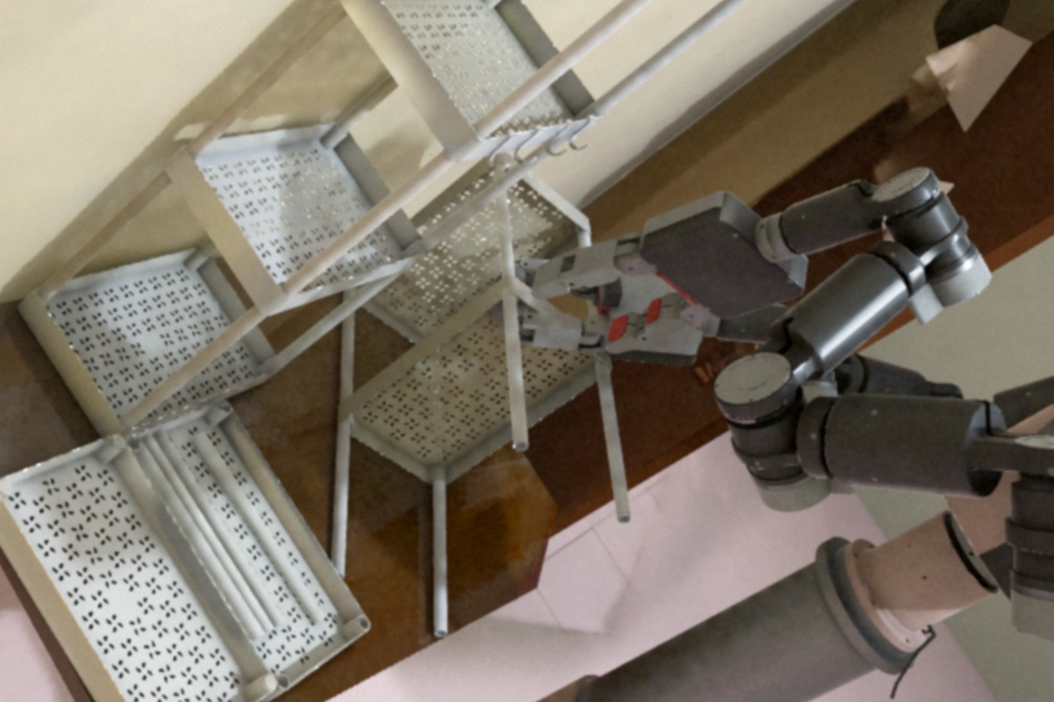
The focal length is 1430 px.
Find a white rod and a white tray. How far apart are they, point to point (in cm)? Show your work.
White rod: at (317, 616), depth ≈ 165.0 cm
White tray: at (346, 612), depth ≈ 169.4 cm
Offset across the image ≈ 3.2 cm
Depth offset = 169.4 - 165.0 = 4.4 cm
Straight-line distance = sqrt(offset across the image^2 + depth offset^2) = sqrt(3.2^2 + 4.4^2) = 5.4 cm
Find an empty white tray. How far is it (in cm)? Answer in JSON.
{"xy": [216, 624], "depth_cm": 153.9}
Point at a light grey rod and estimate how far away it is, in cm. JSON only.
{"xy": [602, 378], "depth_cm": 181.0}
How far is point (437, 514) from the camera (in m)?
1.936
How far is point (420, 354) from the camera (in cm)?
183.0
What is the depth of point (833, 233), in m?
1.371
